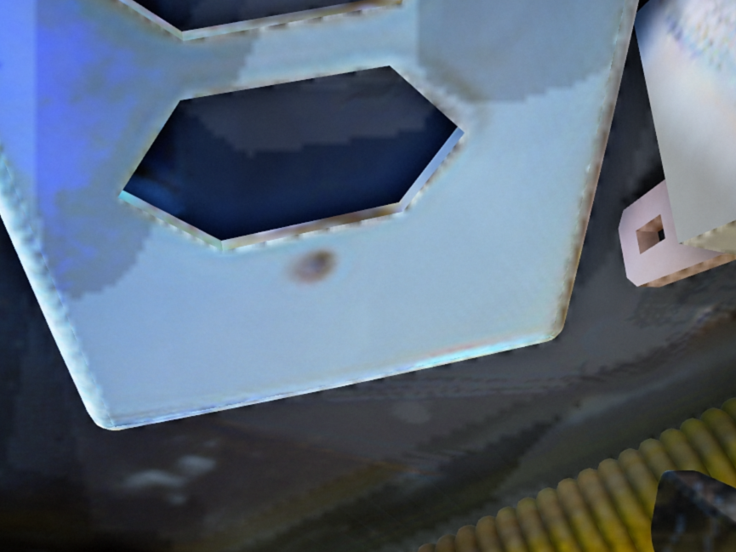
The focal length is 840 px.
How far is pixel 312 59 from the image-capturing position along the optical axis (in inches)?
3.36

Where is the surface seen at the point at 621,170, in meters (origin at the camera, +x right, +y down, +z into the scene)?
(0.035, -0.015, 0.118)

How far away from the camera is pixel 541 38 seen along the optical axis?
0.09 m

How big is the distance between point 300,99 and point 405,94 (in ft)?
0.04

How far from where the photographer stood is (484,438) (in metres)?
0.16

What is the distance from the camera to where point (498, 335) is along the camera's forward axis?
4.94 inches

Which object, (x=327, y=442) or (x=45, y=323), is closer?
(x=45, y=323)

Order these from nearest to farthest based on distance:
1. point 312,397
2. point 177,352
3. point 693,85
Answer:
point 693,85
point 177,352
point 312,397

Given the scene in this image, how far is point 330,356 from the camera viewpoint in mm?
119

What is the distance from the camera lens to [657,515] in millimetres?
100

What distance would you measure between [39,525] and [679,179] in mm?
124

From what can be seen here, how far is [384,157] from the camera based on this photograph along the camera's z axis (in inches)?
4.28

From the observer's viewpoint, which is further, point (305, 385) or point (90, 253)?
point (305, 385)

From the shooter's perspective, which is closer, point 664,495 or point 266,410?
point 664,495

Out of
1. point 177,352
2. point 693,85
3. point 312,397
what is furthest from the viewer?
point 312,397

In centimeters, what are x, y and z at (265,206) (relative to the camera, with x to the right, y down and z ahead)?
(-1.3, -0.9, 11.1)

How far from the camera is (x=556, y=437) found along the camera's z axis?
6.42 inches

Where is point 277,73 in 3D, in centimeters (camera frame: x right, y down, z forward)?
(-0.9, -2.1, 8.6)

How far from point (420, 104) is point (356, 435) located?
0.07 m

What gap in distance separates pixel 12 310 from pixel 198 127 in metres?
0.04

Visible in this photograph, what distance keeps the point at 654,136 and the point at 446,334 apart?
0.130 feet

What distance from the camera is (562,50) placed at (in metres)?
0.09
